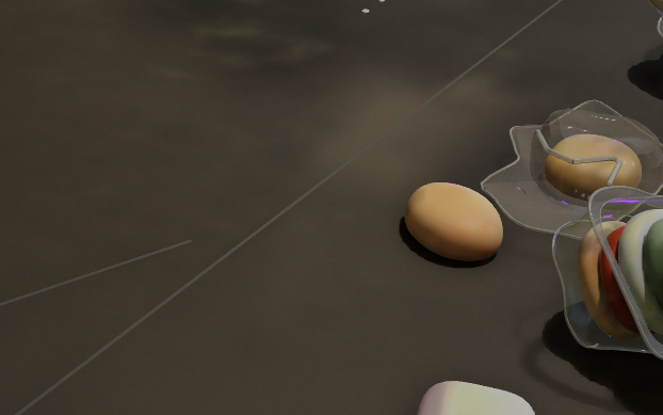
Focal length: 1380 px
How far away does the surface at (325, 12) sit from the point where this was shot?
15.3 in, roughly.

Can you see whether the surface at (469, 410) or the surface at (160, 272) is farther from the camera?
The surface at (160, 272) is further.

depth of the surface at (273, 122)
13.4 in or so.

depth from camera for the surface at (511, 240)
Roughly 12.1 in.

